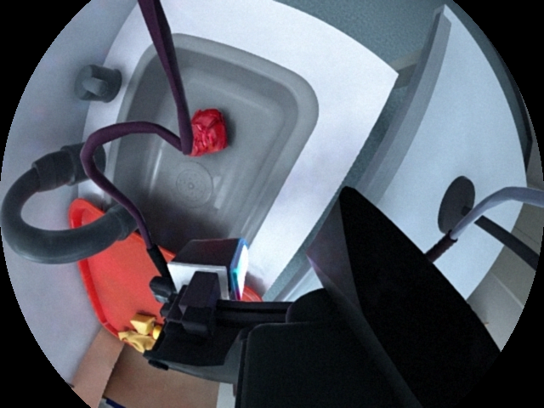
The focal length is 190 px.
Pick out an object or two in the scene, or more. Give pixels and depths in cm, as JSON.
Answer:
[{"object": "tap knob", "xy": [101, 89], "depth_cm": 7.8}, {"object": "yellow wedge", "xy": [147, 320], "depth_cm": 21.4}]

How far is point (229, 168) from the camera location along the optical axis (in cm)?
21.4

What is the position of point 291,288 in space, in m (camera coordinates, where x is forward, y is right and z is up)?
(0.188, 0.021, -0.091)

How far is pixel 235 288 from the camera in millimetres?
71

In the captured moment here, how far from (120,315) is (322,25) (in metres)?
0.54

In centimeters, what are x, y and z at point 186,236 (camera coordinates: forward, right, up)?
(24.9, -12.3, -4.7)

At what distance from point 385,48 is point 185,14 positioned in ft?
3.62

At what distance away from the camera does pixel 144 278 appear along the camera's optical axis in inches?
7.77

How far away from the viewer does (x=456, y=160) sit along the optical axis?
0.14 meters

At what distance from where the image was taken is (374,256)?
0.03m

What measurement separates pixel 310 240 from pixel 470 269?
0.86 m

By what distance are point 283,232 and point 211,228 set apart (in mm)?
114

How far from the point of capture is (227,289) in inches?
2.64

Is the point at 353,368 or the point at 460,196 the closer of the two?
the point at 353,368

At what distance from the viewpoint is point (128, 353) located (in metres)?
0.28

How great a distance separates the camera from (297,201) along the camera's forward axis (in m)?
0.17

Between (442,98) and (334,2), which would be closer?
(442,98)

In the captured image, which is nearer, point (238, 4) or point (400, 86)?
point (238, 4)
